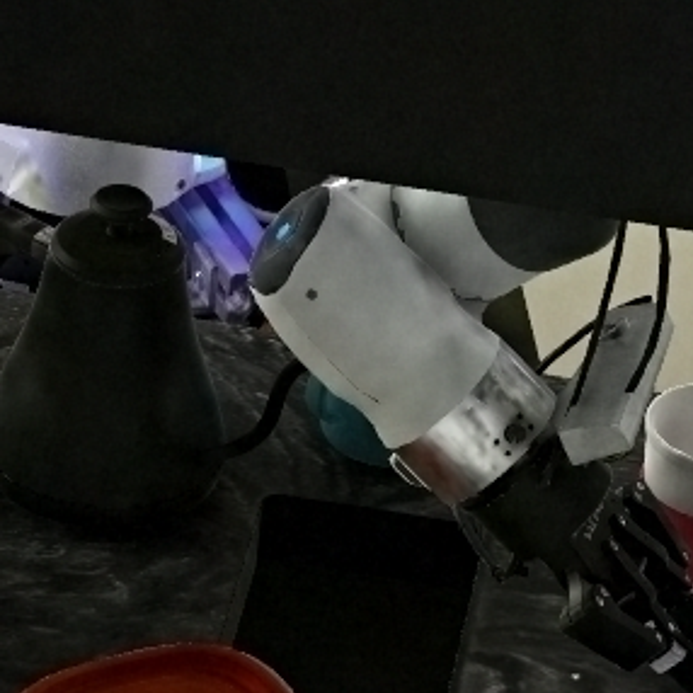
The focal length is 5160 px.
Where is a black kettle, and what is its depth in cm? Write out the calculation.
Location: (83, 420)
Opposite edges: (76, 525), (155, 281)
Size in the image = √((155 − 76)² + (525 − 281)²) = 256 px
Real size ≈ 16.0 cm
Depth = focal length × real size ÷ size in the image = 5160 × 16.0 ÷ 256 = 322.5 cm
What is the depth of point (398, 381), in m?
2.84
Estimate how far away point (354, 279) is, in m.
2.82
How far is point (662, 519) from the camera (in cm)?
297.1
